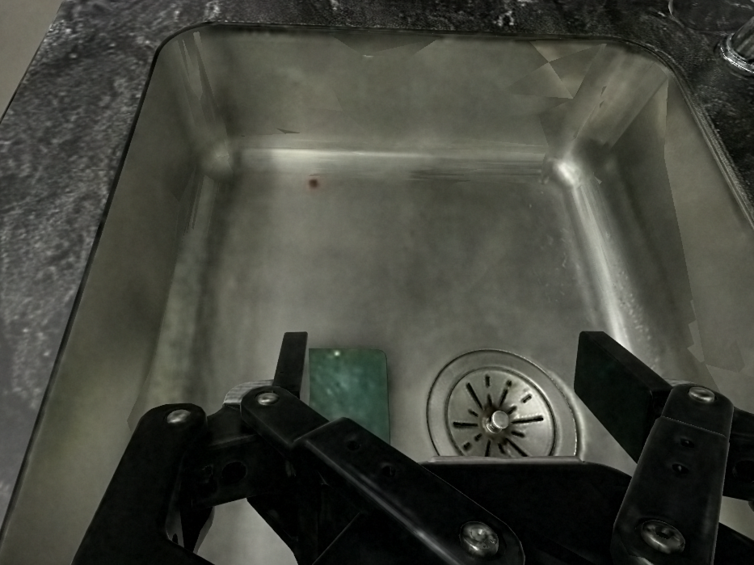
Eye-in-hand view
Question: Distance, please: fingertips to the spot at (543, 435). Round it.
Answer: 27cm

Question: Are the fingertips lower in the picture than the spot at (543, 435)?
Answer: nope

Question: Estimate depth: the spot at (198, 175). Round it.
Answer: 46cm

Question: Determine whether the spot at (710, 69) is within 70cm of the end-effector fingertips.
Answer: yep

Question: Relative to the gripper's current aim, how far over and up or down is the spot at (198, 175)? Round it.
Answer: left: 16cm, then up: 2cm

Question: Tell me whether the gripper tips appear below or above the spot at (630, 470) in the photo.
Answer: above

